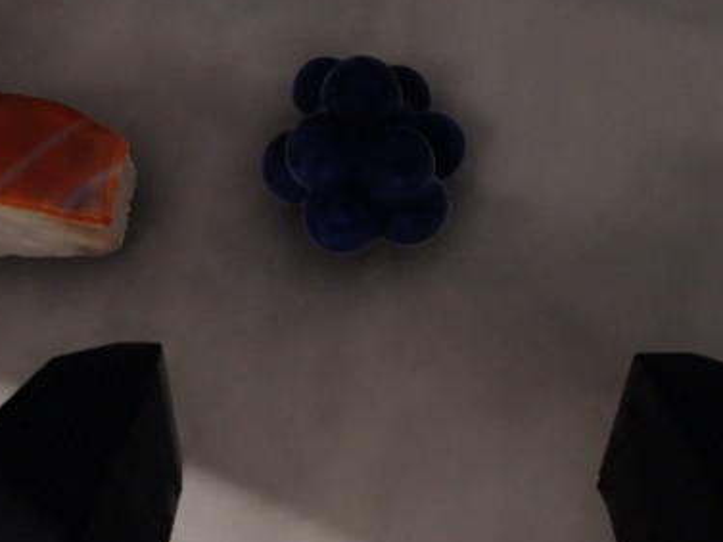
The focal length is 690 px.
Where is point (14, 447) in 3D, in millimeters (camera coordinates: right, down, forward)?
(-30, 15, 60)

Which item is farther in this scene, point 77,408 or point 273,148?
point 273,148

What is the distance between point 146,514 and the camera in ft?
0.227

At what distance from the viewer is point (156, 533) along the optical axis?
2.86 inches

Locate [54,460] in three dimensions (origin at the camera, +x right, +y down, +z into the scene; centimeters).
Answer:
(-2.6, 1.6, 5.8)

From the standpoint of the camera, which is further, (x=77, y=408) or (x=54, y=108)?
(x=54, y=108)

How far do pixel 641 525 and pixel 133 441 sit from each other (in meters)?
0.053

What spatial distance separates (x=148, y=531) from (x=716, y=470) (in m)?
0.054

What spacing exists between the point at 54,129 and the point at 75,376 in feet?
0.308

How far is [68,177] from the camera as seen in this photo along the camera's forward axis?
0.143 m

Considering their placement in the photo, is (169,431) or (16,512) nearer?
(16,512)

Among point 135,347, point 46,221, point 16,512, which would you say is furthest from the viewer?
point 46,221

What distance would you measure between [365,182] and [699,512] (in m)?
0.097

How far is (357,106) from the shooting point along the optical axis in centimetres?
14.5

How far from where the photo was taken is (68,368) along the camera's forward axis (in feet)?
0.233

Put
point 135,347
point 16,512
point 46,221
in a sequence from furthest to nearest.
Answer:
1. point 46,221
2. point 135,347
3. point 16,512

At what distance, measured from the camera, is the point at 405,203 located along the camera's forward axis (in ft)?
0.479

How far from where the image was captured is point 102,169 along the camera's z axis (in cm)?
14.8

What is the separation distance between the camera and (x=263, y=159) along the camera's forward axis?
0.508 feet

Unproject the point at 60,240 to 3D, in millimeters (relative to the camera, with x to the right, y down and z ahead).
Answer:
(-65, -7, 147)

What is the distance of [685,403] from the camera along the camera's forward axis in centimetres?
6.8
